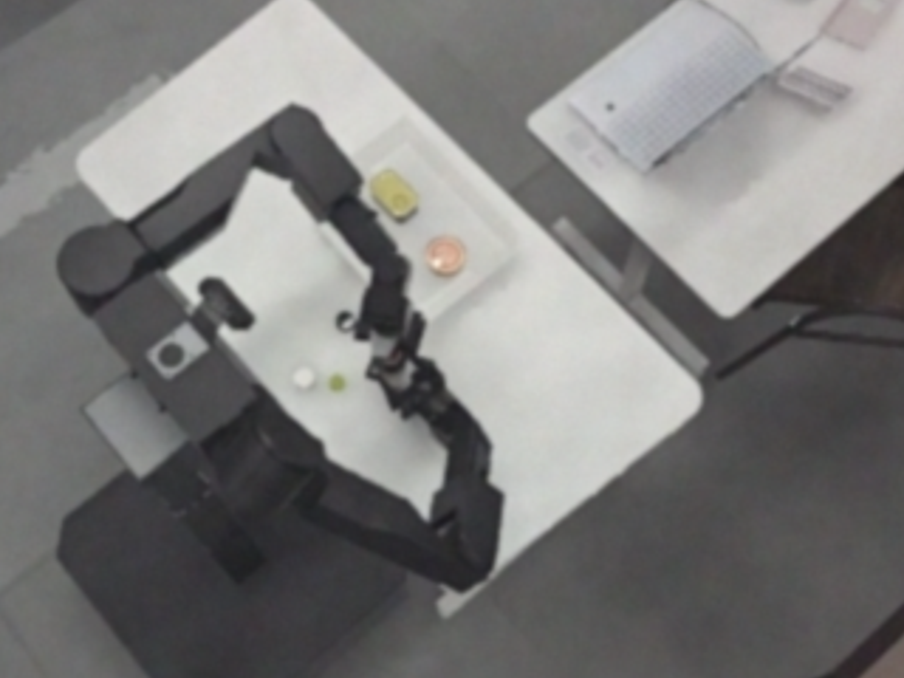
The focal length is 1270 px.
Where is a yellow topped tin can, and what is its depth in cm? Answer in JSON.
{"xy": [391, 196], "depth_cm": 243.3}
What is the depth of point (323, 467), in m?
1.818
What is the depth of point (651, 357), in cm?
235.8
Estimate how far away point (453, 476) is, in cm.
209.7
